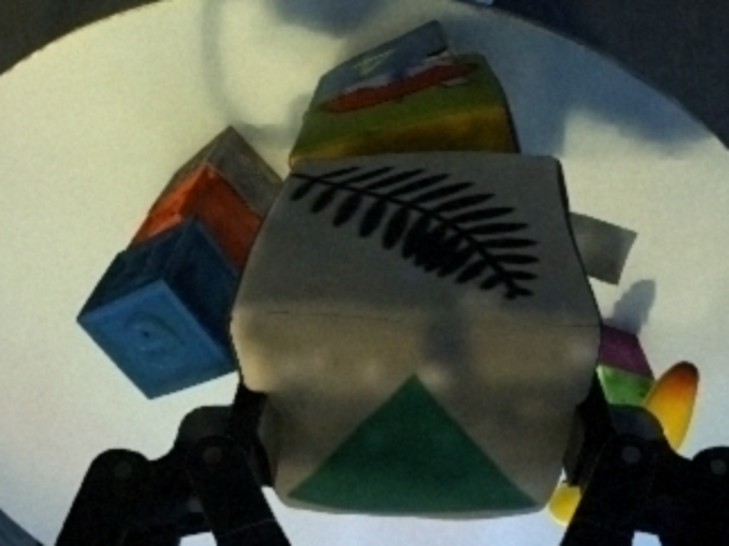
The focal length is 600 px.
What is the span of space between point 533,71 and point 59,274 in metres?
0.380

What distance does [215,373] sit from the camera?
0.836 ft

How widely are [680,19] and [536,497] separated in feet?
3.646

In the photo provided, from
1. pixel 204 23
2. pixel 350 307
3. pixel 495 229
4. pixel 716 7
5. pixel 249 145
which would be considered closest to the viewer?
pixel 350 307

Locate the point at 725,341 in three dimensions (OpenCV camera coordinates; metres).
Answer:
(0.309, 0.065, 0.447)

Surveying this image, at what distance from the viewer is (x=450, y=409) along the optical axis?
0.407 ft

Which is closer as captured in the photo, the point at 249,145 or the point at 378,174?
the point at 378,174

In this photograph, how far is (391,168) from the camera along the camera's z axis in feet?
0.543

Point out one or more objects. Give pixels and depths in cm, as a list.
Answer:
- grey block (222, 154): 33.7 cm
- dark blue block (143, 326): 24.0 cm

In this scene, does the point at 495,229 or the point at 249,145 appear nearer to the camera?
the point at 495,229

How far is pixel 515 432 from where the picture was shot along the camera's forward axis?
0.410 feet

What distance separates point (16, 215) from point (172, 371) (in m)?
0.246

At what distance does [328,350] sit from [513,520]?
0.583 m

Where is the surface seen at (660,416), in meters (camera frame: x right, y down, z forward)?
(0.170, 0.087, 0.313)

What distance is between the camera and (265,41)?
32.4 cm

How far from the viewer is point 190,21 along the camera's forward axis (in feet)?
1.042

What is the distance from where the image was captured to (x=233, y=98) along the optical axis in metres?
0.346

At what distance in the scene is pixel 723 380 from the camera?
18.72 inches
